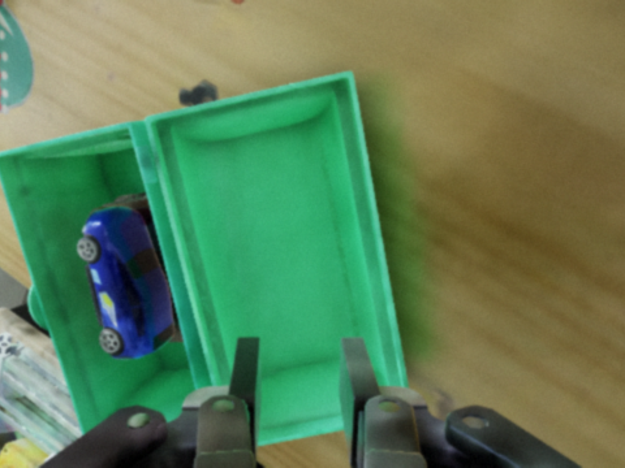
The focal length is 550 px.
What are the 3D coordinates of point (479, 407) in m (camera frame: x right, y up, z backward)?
(0.039, -0.041, -0.131)

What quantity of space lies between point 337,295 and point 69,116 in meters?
0.173

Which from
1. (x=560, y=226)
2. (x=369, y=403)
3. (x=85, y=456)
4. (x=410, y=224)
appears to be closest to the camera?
(x=85, y=456)

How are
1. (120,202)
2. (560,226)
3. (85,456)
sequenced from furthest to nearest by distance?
(120,202), (560,226), (85,456)

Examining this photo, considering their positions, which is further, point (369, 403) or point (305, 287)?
point (305, 287)

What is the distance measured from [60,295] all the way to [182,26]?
137mm

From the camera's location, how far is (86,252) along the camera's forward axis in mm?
223

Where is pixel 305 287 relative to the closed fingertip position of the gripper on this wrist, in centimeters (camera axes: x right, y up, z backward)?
(0.1, 1.8, -7.4)

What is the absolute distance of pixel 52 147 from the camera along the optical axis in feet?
0.743

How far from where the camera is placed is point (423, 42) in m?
0.213

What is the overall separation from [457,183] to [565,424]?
109 mm

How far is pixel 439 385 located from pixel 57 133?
23.6cm

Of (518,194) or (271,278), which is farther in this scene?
(271,278)

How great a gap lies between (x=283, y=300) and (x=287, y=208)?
0.140 feet

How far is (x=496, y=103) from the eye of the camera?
209mm

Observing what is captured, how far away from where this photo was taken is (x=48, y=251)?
24.5cm

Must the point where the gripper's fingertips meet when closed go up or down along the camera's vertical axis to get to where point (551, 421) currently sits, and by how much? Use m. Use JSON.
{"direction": "down", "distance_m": 0.035}

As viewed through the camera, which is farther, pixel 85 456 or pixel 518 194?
pixel 518 194

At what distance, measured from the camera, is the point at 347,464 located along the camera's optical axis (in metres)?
0.277

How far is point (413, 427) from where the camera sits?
0.407 ft

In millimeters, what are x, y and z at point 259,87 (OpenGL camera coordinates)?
(-24, 65, -243)

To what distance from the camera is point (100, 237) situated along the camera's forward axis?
0.728ft

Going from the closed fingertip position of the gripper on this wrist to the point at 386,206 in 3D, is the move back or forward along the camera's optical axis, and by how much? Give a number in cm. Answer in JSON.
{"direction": "forward", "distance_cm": 5.9}

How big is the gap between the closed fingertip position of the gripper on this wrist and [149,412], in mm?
62

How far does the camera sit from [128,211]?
23.8cm

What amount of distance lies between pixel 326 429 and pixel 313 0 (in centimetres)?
17.5

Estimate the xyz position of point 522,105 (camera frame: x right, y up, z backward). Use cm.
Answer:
(7.7, 4.7, -20.6)
